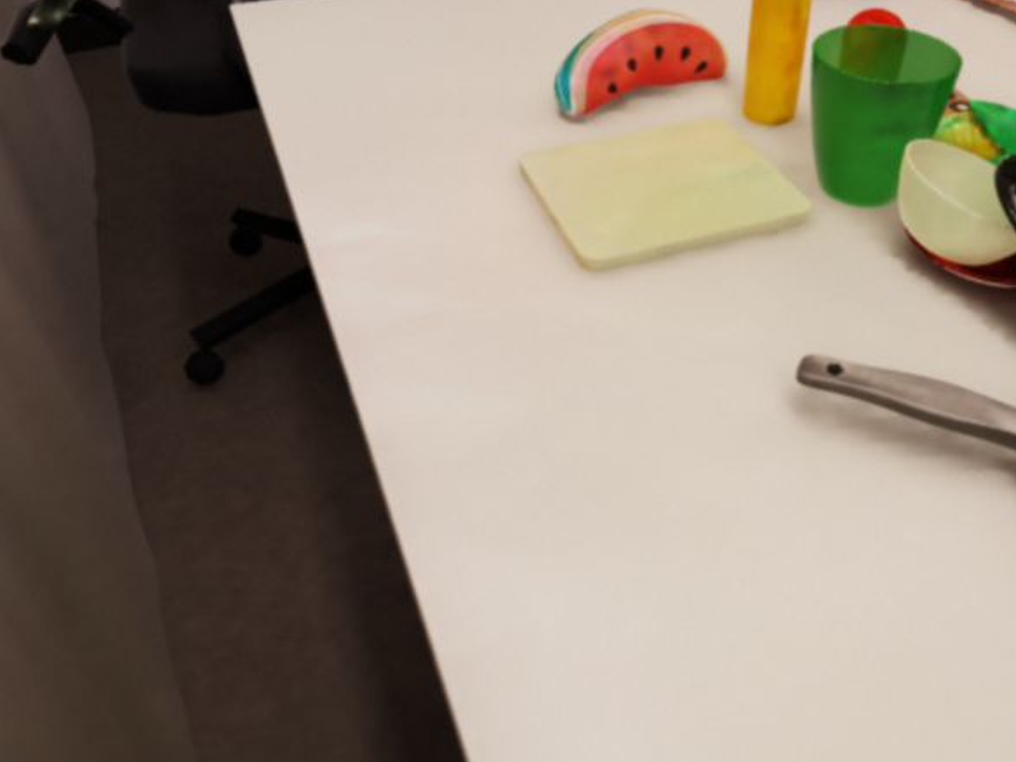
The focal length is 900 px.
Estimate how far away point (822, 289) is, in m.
0.447
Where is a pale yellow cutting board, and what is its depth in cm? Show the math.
Location: (696, 197)
Endpoints: (546, 215), (777, 169)
Span in pixels = √((777 - 546)² + (215 - 169)²) = 236 px
True span ≈ 13.8 cm
Distance = focal length · true span / span in pixels = 900 · 13.8 / 236 = 52.6 cm
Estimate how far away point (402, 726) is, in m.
1.057
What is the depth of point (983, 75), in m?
0.644
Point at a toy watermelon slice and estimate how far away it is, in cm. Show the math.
Location: (620, 65)
Endpoints: (624, 14), (644, 86)
Span in pixels = √((644 - 624)² + (86 - 14)²) = 75 px
True span ≈ 4.9 cm
Distance = focal length · true span / span in pixels = 900 · 4.9 / 75 = 58.8 cm
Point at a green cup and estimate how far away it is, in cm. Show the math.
Location: (875, 113)
Endpoints: (886, 26), (886, 205)
Span in pixels = 205 - 26 = 179 px
True span ≈ 9.9 cm
Distance = focal length · true span / span in pixels = 900 · 9.9 / 179 = 49.8 cm
